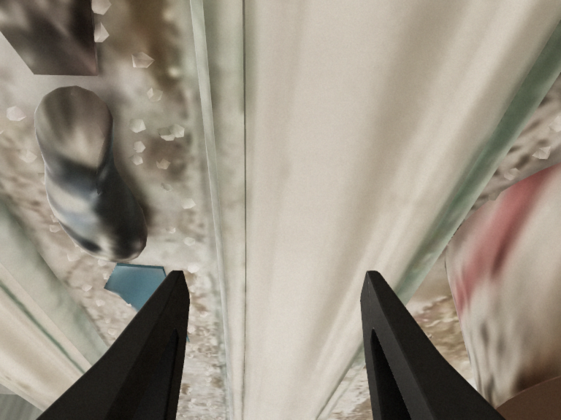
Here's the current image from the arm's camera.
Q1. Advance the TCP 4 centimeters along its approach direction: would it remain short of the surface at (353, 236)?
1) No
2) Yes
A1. 2)

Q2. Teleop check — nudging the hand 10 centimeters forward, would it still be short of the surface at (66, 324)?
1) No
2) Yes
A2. 1)

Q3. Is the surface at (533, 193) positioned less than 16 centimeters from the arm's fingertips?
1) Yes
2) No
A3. 1)

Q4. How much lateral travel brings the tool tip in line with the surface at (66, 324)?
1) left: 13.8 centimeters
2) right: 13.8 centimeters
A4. 1)

